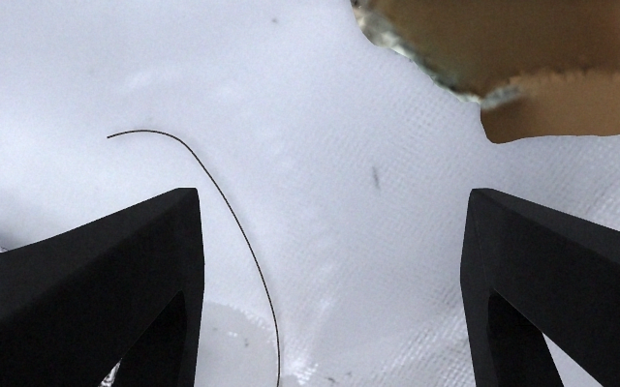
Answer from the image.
Query: How far does the spot at [387, 292] lie from the point of view of this shot (inches)?
Result: 7.4 inches.
Query: Which one is farther, camera-wise: the spot at [249, 173] or the spot at [503, 235]?
Result: The spot at [249, 173].
Query: In this picture, how far from the camera is the spot at [360, 78] (inches)?
Result: 6.6 inches.
Query: What's the distance from my viewpoint to the spot at [449, 57] (inches)?
Result: 6.4 inches.
Query: Distance of the spot at [475, 51] from the lens (inches)?
Result: 6.3 inches.
